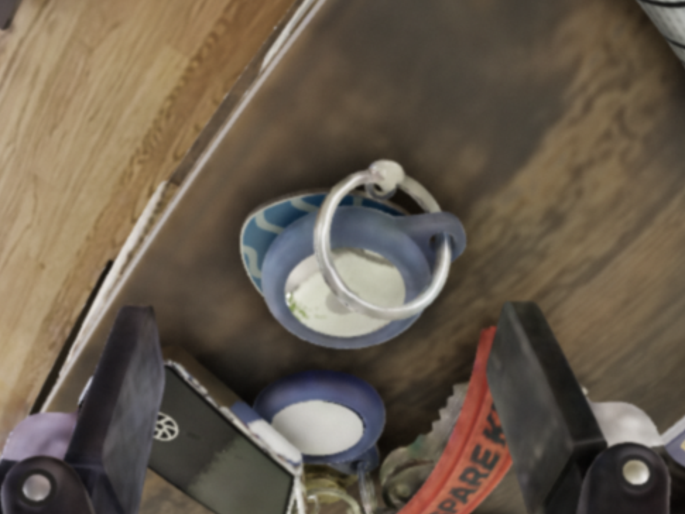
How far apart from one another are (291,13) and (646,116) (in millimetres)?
645

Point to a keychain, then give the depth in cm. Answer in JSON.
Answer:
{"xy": [332, 271], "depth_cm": 9.7}

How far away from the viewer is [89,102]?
826 mm

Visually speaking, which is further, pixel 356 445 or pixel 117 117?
pixel 117 117

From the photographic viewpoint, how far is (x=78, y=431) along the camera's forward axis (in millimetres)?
68

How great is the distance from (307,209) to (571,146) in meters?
0.060

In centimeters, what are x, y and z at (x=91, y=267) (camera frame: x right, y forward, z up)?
(-51.9, 101.7, -2.9)

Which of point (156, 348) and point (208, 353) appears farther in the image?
point (208, 353)

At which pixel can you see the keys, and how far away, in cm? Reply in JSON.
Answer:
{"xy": [237, 472], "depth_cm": 13.7}

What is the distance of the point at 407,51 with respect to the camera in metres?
0.096

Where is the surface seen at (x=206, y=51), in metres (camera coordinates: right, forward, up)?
(-0.218, 0.795, 0.332)

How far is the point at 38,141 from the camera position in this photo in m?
0.857

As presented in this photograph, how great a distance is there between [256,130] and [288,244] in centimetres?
2.4

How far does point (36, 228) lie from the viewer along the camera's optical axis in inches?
37.72

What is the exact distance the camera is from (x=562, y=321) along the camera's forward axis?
5.43 inches

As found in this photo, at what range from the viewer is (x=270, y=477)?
5.44 inches

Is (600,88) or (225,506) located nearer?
(600,88)

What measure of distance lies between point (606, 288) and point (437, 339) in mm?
49

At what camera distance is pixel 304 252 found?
0.348ft
